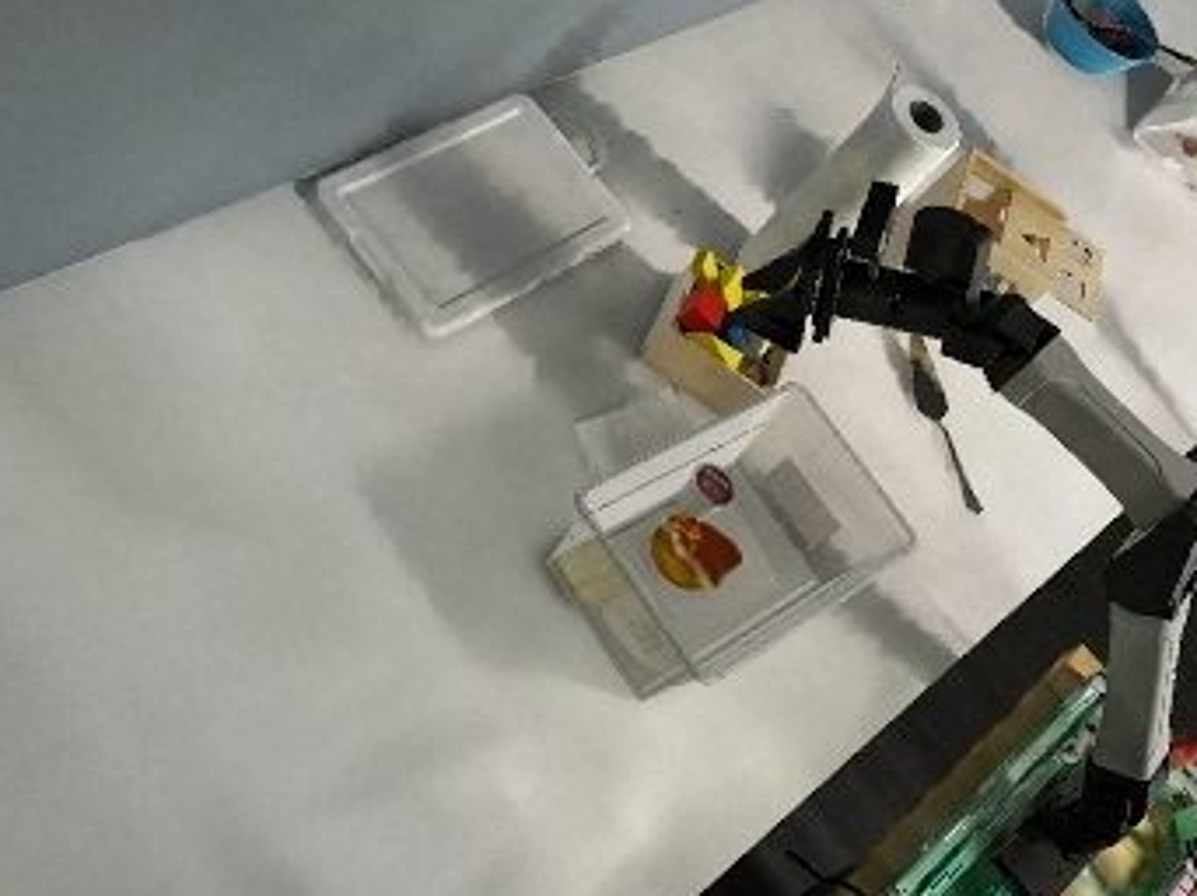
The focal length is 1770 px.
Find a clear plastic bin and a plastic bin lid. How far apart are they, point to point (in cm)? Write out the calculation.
Clear plastic bin: pixel (841, 540), depth ≈ 174.4 cm
Plastic bin lid: pixel (537, 201), depth ≈ 187.5 cm
Gap in the image plane ≈ 45.2 cm
Depth gap = 187.5 - 174.4 = 13.1 cm
Total distance = sqrt(gap in the image plane^2 + depth gap^2) = sqrt(45.2^2 + 13.1^2) = 47.1 cm
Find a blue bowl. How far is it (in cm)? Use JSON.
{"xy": [1100, 57], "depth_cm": 245.4}
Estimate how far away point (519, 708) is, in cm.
154.0
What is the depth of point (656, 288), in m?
1.90
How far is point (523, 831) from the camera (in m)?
1.48
